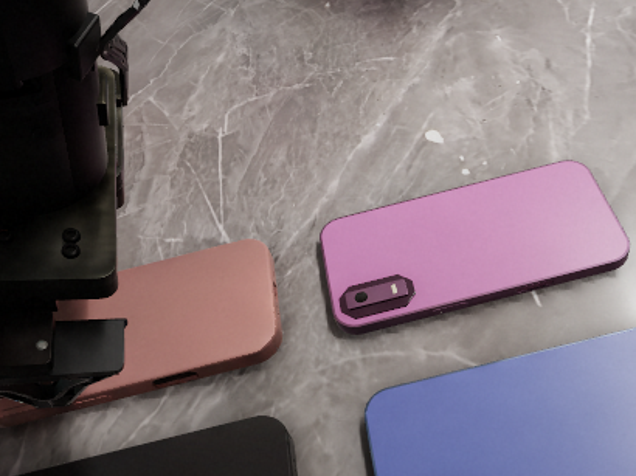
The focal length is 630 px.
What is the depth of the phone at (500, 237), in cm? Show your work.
Actual span ≈ 14.7 cm
Edge pixels: (327, 281), (611, 209)
Span in the image = √((611 - 327)² + (281 - 209)²) = 293 px
Distance = focal length · actual span / span in the image = 630 · 14.7 / 293 = 31.6 cm
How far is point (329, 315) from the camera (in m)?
0.314
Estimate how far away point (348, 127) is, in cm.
39.4
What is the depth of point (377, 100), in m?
0.405
